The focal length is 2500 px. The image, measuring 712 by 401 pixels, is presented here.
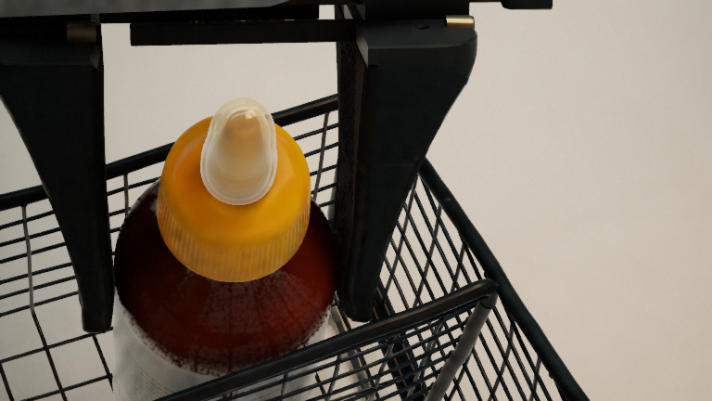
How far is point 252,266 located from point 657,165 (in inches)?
9.60

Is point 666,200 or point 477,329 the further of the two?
point 666,200

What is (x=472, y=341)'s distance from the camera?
578 millimetres

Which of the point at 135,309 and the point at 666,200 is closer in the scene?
the point at 135,309

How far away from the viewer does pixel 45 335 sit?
697 mm

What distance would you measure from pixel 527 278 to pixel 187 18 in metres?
0.20

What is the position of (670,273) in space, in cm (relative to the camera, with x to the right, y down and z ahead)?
(9.1, 2.1, 72.2)

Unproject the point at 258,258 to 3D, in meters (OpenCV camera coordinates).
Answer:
(-0.020, 0.012, 0.516)

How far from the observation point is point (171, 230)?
1.699 feet

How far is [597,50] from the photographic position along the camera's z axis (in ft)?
2.45

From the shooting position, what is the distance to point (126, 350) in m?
0.58

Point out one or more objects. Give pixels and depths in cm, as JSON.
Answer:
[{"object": "black wire rack", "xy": [390, 326], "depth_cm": 54.1}]

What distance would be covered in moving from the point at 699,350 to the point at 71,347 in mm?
178

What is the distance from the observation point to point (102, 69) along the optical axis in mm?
513

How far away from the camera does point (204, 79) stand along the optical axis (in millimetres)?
732

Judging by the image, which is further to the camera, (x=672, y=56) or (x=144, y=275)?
(x=672, y=56)

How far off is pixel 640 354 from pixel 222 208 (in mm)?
234

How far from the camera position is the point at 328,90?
73.4 centimetres
